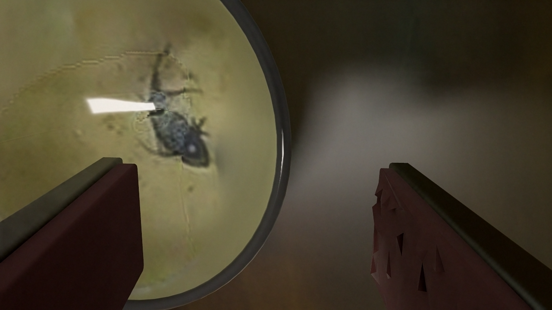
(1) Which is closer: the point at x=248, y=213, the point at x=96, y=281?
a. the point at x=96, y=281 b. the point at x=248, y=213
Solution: a.
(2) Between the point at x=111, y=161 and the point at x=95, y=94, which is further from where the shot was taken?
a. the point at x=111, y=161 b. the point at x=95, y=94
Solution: b.
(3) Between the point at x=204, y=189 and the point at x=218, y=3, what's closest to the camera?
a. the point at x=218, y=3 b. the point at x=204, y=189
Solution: a.
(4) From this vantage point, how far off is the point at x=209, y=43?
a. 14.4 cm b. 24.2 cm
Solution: a.
